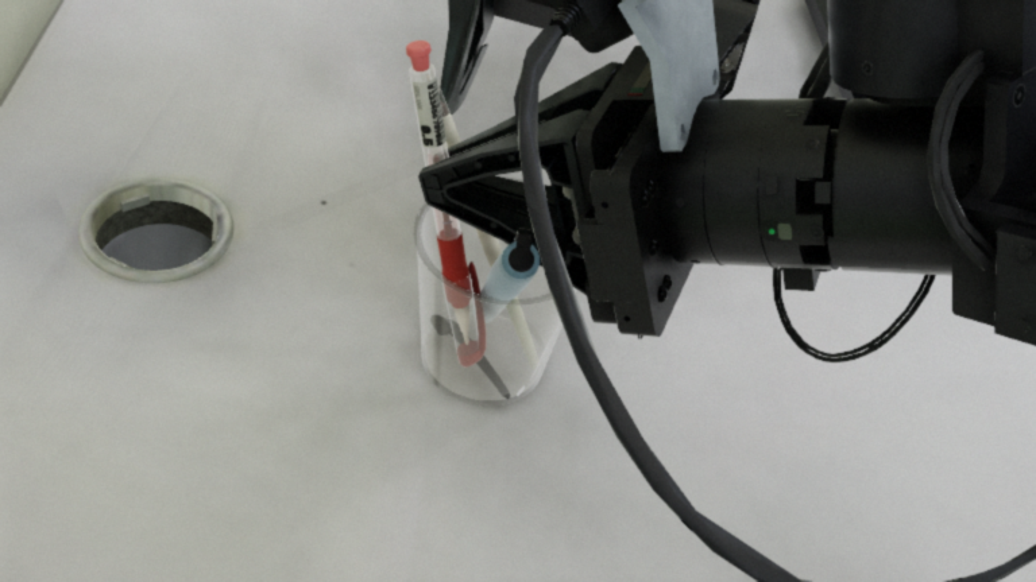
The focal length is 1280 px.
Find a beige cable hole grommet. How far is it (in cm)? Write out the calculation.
Pixel: (134, 196)
Edges: (78, 230), (233, 230)
Size in pixels = 233 - 78 = 155 px
Physical size ~ 6.9 cm
Depth = focal length * physical size / size in pixels = 1280 * 6.9 / 155 = 57.0 cm
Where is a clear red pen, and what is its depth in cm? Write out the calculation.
Pixel: (418, 74)
Edges: (417, 40), (437, 162)
Size in pixels = sqrt((437 - 417)**2 + (162 - 40)**2) = 124 px
Physical size ~ 4.7 cm
Depth = focal length * physical size / size in pixels = 1280 * 4.7 / 124 = 48.5 cm
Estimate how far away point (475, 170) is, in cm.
47.2
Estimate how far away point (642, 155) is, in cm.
40.6
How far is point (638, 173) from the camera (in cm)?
40.3
